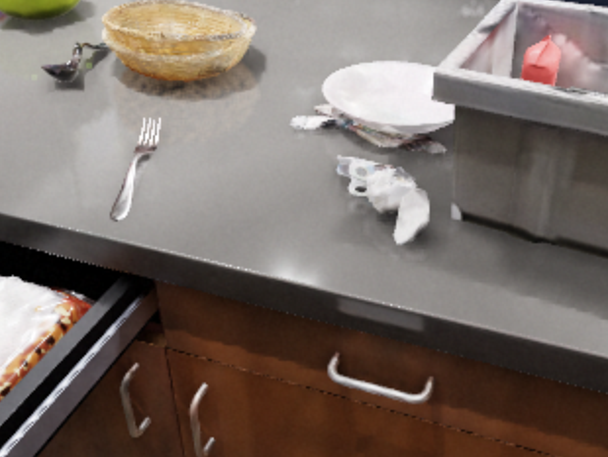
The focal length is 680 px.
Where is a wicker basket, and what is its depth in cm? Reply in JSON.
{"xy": [173, 24], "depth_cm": 111.4}
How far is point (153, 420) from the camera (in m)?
0.856
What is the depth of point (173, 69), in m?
0.968
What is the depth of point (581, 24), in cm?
78.9
